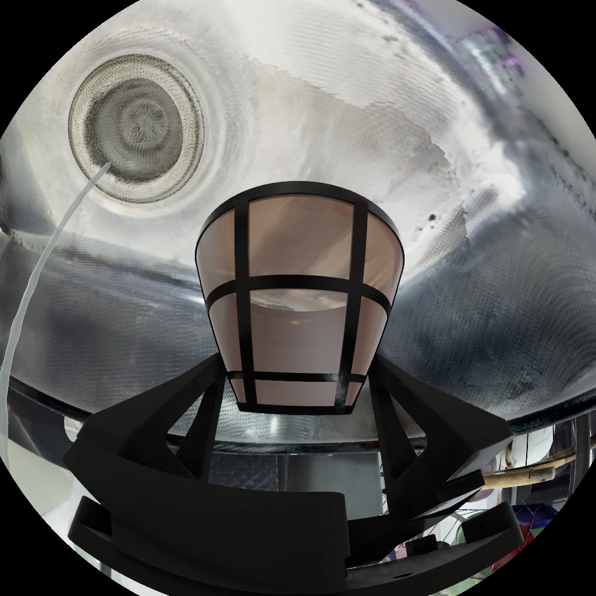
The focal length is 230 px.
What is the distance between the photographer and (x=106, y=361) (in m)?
0.175

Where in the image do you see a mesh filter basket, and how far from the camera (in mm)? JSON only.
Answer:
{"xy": [282, 266], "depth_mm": 86}

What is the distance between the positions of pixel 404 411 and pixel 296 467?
0.181m

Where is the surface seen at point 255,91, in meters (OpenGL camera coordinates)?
(-0.023, 0.113, -0.090)

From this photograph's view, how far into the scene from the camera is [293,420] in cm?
24.2

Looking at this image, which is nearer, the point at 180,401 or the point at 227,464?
the point at 180,401

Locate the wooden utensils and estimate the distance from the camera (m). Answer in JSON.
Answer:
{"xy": [488, 479], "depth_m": 0.134}

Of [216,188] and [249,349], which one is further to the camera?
[216,188]

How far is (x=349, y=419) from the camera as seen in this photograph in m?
0.234

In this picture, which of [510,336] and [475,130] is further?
[510,336]

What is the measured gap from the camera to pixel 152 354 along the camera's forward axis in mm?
204

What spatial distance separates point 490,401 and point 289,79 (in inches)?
9.79

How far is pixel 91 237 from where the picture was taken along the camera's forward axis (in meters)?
0.167

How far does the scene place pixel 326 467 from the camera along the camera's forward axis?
233 millimetres

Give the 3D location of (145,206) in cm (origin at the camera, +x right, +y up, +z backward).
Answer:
(-12.8, 7.7, -15.7)

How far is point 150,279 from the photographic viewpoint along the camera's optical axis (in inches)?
8.58

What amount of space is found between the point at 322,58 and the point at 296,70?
0.050 ft

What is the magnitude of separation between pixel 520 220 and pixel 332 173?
0.152 meters

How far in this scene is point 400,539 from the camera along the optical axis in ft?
0.161
